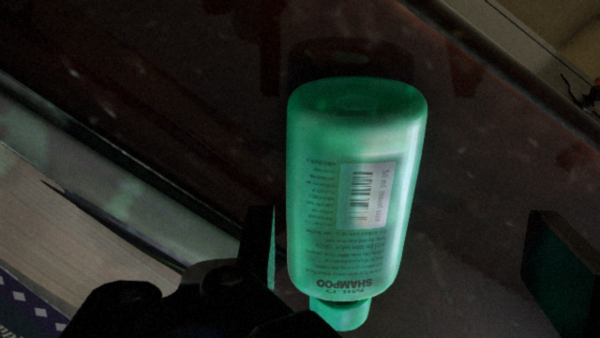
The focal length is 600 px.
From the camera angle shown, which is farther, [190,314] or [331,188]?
[331,188]

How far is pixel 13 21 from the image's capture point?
0.539ft

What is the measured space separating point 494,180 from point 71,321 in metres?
0.148

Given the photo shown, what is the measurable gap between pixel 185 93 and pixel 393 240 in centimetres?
8.1

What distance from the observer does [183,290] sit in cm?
12.4

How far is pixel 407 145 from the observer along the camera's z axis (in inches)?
6.57

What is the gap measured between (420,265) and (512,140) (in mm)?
66

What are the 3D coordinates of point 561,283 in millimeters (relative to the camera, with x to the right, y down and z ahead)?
(62, 27, 142)

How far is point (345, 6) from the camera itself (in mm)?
162

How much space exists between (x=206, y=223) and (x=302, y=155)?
2.30 inches

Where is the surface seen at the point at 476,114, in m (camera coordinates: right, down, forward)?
(0.055, -0.017, 0.186)

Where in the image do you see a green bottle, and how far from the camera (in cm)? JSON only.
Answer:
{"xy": [328, 215], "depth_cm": 18.2}

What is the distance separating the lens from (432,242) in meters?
0.225

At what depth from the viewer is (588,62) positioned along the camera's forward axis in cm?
46.1

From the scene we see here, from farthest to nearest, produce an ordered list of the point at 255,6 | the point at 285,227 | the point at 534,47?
the point at 534,47
the point at 285,227
the point at 255,6

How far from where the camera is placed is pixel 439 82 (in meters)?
0.178

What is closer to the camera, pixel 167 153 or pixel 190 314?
pixel 190 314

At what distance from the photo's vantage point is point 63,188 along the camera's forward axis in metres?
0.168
